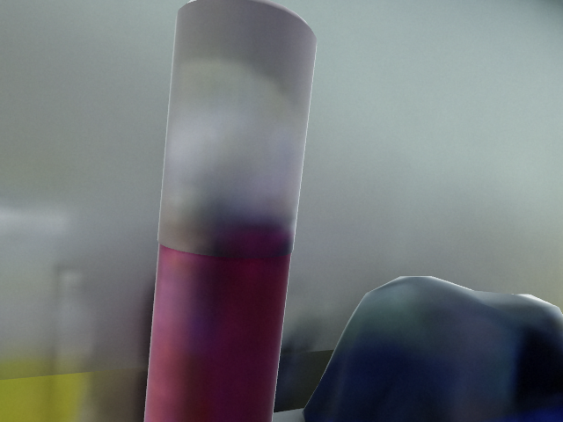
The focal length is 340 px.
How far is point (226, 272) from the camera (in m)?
0.11
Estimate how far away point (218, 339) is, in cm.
10.9
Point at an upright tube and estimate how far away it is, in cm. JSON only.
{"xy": [190, 356], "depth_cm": 10.9}
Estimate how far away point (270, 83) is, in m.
0.10
